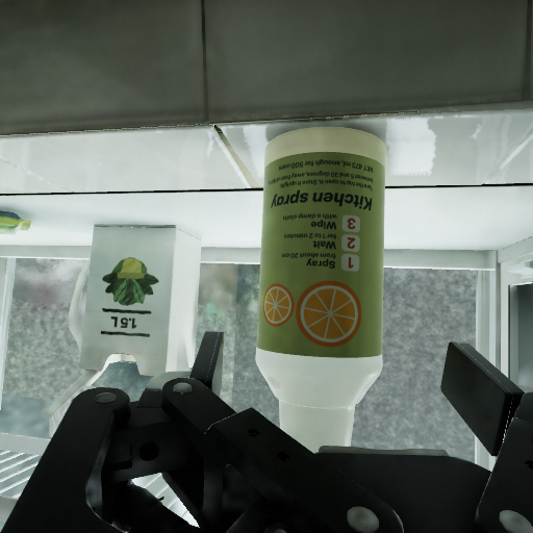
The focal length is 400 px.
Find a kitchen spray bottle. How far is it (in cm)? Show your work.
Position in the image: (302, 283)
Endpoints: (259, 288), (382, 290)
Apparent size = √((382 − 259)² + (290 − 288)²) = 123 px
Actual size ≈ 6.3 cm
Distance = focal length × actual size / apparent size = 400 × 6.3 / 123 = 20.5 cm
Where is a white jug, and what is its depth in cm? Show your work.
Position in the image: (137, 282)
Endpoints: (72, 295), (197, 302)
Apparent size = √((197 − 72)² + (302 − 295)²) = 125 px
Actual size ≈ 16.3 cm
Distance = focal length × actual size / apparent size = 400 × 16.3 / 125 = 52.2 cm
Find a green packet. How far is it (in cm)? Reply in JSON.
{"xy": [9, 221], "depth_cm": 43.1}
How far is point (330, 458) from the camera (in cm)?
8.6
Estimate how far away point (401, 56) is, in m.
0.190
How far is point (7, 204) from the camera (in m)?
0.410
